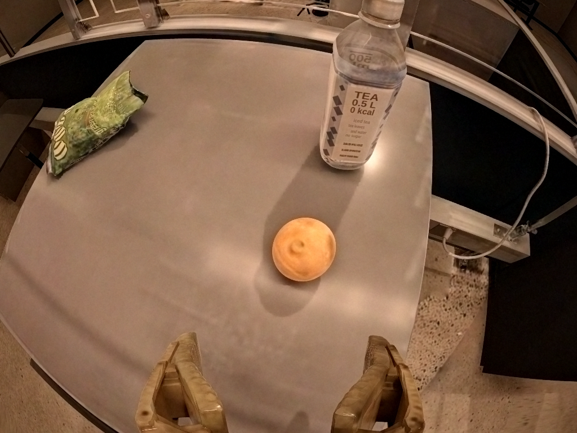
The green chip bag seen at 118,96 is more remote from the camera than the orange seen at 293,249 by 3.9 in.
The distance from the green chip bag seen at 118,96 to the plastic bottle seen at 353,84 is 13.3 in.
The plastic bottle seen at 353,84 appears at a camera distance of 7.3 in.
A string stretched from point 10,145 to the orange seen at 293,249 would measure 49.5 in.
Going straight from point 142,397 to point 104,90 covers 17.2 in.
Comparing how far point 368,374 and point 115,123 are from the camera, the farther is point 115,123.
